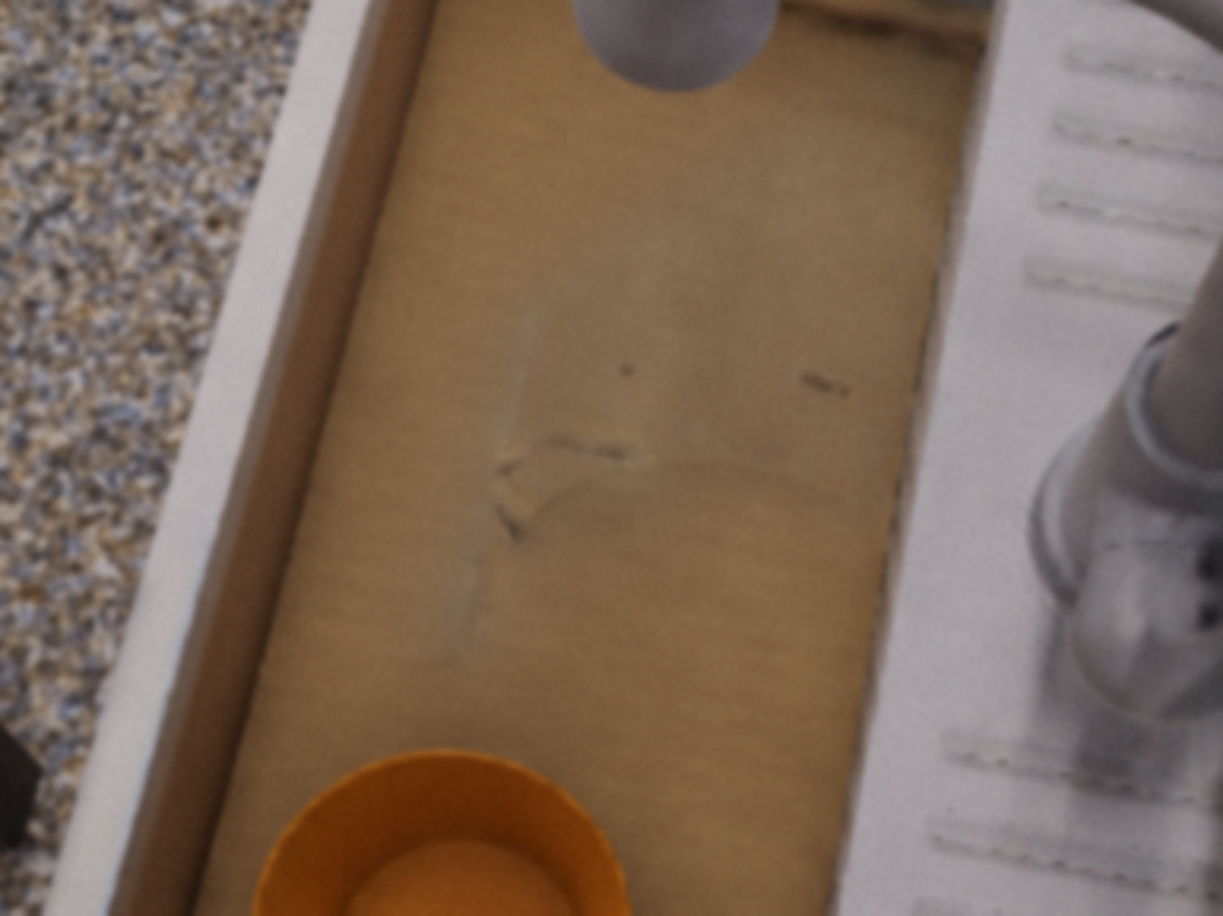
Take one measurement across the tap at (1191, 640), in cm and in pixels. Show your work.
Real size ~ 3.3 cm
Edges: (1190, 548), (1193, 722)
Size in pixels = sqrt((1193 - 1190)**2 + (722 - 548)**2) = 174 px
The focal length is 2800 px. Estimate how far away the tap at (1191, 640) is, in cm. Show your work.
Depth = focal length * real size / size in pixels = 2800 * 3.3 / 174 = 53.1 cm
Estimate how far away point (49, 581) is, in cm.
114.1
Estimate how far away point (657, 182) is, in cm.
73.1
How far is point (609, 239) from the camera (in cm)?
72.4
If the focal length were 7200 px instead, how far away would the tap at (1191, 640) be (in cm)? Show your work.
Depth = focal length * real size / size in pixels = 7200 * 3.3 / 174 = 136.6 cm
